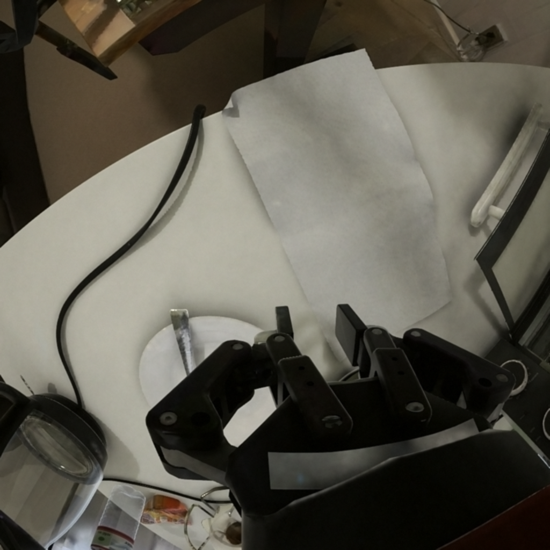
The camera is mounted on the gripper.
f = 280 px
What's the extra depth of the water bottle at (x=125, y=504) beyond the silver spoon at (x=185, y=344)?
2.2 inches

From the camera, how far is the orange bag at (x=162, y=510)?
12.9 inches

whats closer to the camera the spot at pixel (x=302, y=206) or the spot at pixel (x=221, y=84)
The spot at pixel (x=302, y=206)

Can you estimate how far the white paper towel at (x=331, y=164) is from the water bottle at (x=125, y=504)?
21.7 inches

